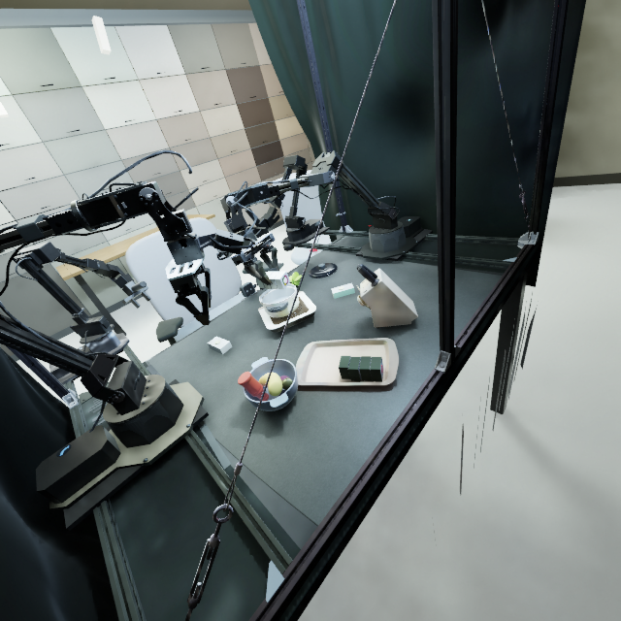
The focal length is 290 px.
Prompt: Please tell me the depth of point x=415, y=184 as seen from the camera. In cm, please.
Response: 109 cm

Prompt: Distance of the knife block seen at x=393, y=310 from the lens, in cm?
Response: 70 cm

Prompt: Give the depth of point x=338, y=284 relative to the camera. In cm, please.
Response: 99 cm

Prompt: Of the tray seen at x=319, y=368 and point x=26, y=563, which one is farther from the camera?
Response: The tray seen at x=319, y=368

